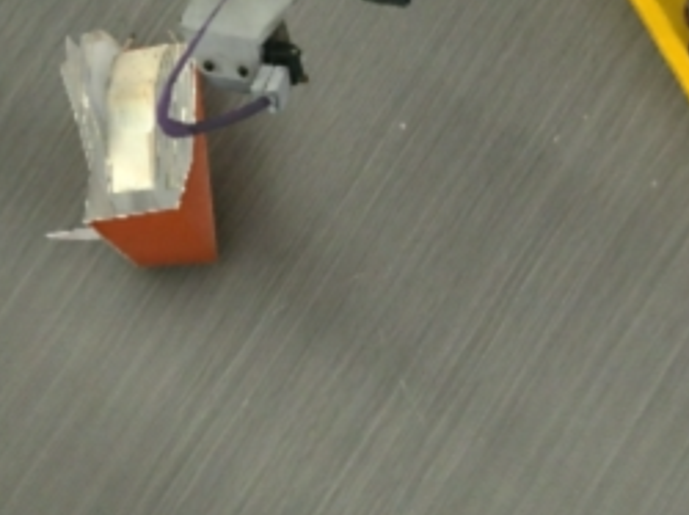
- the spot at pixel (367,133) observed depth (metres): 2.2
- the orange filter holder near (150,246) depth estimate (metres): 2.2
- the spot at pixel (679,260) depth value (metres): 2.2
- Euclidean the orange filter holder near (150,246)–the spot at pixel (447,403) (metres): 0.2
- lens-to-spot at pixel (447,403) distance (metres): 2.2
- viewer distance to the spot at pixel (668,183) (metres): 2.2
